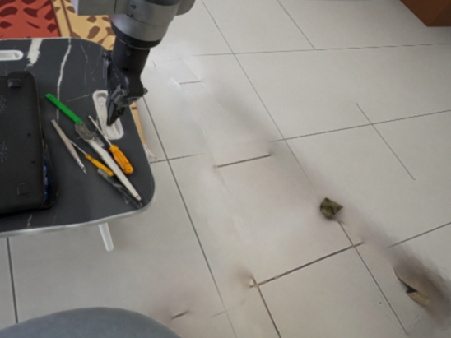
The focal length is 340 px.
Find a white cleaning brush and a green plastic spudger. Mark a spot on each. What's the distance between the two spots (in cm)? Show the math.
White cleaning brush: pixel (83, 132), depth ≈ 55.6 cm
Green plastic spudger: pixel (54, 99), depth ≈ 59.2 cm
Offset in the image plane ≈ 8.6 cm
Depth offset = 59.2 - 55.6 = 3.6 cm
Total distance = √(offset in the image plane² + depth offset²) = √(8.6² + 3.6²) = 9.3 cm
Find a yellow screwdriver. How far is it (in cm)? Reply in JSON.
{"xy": [124, 163], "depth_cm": 54.5}
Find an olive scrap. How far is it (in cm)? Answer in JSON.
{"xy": [330, 210], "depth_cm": 94.9}
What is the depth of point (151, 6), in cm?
38.5
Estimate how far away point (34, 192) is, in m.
0.472
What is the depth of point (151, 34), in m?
0.418
